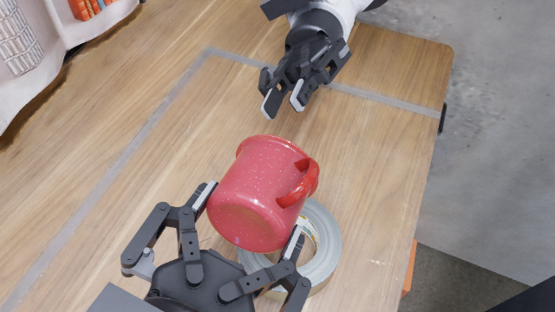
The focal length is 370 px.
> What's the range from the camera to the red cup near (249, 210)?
306 millimetres
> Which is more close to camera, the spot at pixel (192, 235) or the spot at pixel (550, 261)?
the spot at pixel (192, 235)
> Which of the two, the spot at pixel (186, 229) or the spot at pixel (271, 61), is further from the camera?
the spot at pixel (271, 61)
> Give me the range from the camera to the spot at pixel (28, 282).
501 millimetres
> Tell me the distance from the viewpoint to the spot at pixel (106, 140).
643 millimetres
